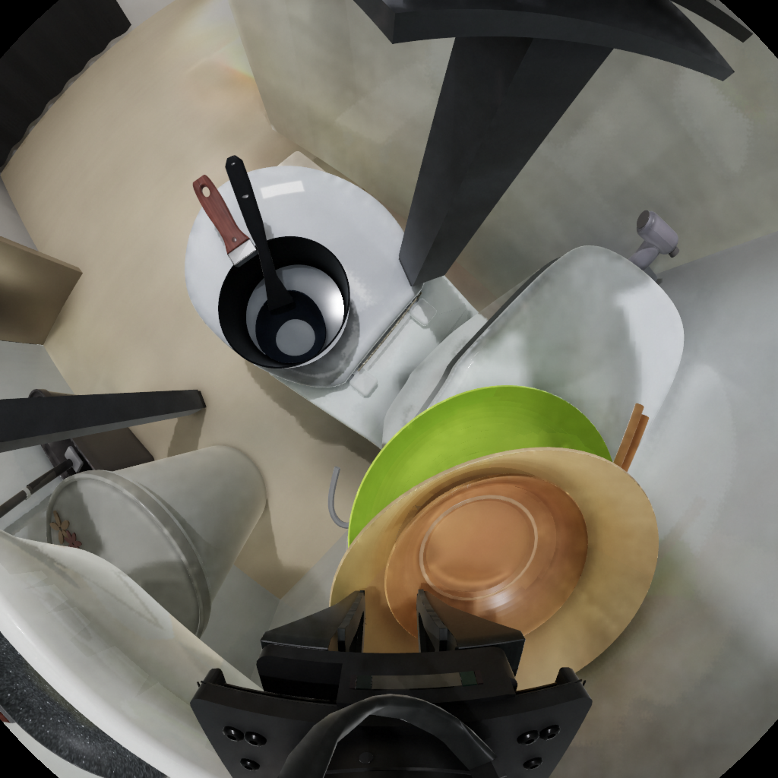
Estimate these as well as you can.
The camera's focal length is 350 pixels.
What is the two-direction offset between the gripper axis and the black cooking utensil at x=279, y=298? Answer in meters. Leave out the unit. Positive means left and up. [0.160, 0.228]
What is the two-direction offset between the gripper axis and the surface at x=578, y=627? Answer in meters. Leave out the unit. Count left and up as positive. [-0.119, -0.047]
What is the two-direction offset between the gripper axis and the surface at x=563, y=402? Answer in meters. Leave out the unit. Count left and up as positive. [-0.110, 0.095]
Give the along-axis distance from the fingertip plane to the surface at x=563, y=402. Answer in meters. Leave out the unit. 0.055
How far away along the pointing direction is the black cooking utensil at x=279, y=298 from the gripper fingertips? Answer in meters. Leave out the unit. 0.336
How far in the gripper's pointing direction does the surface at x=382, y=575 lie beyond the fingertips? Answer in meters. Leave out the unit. 0.037
